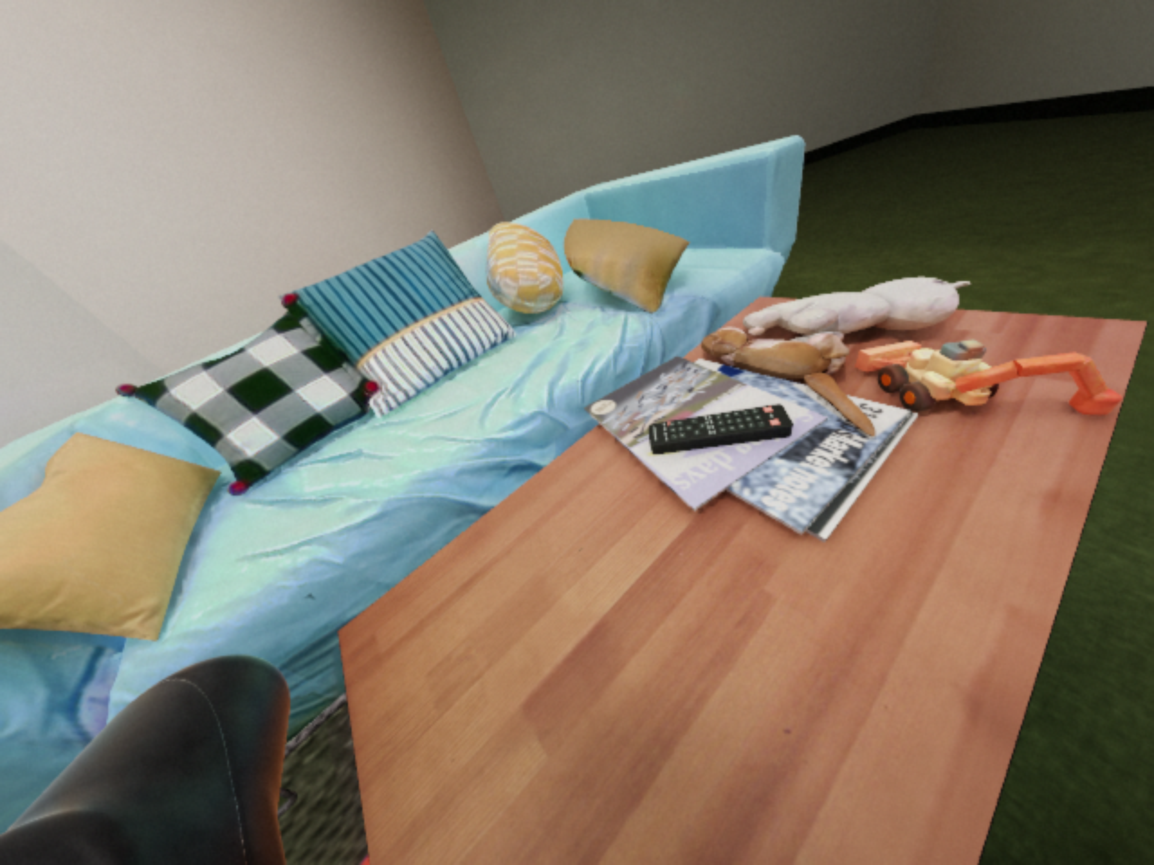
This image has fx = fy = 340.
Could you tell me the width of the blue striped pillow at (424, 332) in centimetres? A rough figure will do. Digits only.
43
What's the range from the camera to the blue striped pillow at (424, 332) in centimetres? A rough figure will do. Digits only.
88
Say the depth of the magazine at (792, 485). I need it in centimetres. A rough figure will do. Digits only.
35
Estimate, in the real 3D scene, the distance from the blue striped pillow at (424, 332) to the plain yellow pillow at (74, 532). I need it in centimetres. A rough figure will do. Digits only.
67
